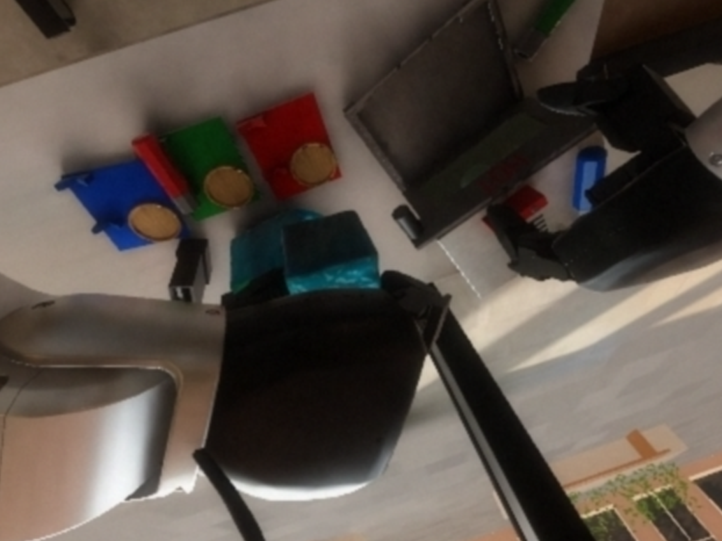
* **the red station @ <299, 143> camera distance (millimetres):** 291
* **dist the green board @ <218, 188> to the blue board @ <129, 197> (millimetres):** 86
* **the green handle @ <527, 44> camera distance (millimetres):** 274
* **nearer item, the black rectangular block @ <190, 281> vs the point at <656, 141>:** point at <656, 141>
* **distance from camera to the blue board @ <129, 197> (millimetres):** 283
* **estimated depth of the green board @ <218, 188> (millimetres):** 300
